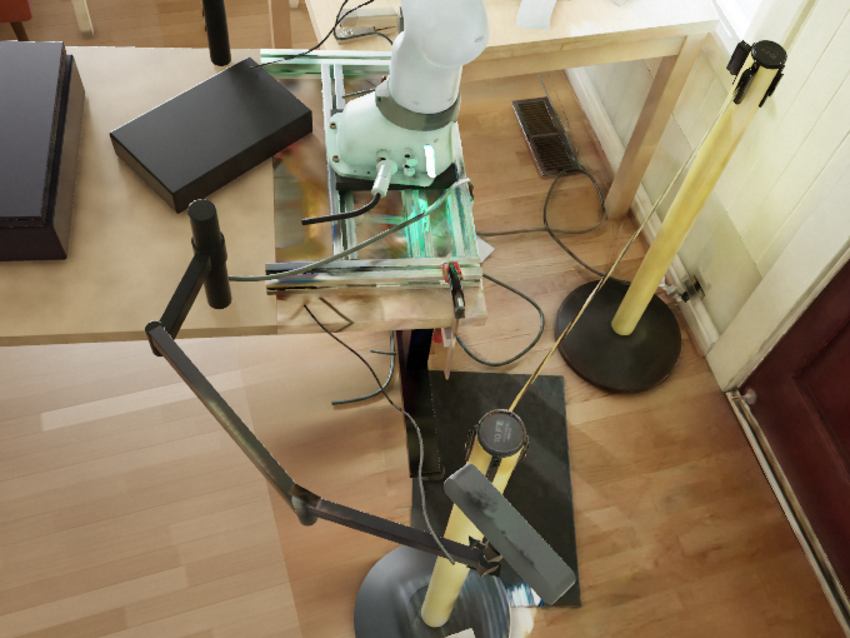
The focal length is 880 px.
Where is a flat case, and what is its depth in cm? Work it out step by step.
Position in the image: (224, 130)
Edge pixels: (138, 176), (284, 86)
Apparent span = sqrt((284 - 138)^2 + (176 - 86)^2) = 172 px
True span ≈ 29.7 cm
Depth = focal length * true span / apparent span = 880 * 29.7 / 172 = 152.0 cm
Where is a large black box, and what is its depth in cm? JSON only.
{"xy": [18, 243], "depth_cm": 132.5}
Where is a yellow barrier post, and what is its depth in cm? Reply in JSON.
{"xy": [629, 352], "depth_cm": 234.9}
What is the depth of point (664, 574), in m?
2.110
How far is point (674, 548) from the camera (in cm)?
214.7
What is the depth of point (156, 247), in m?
1.415
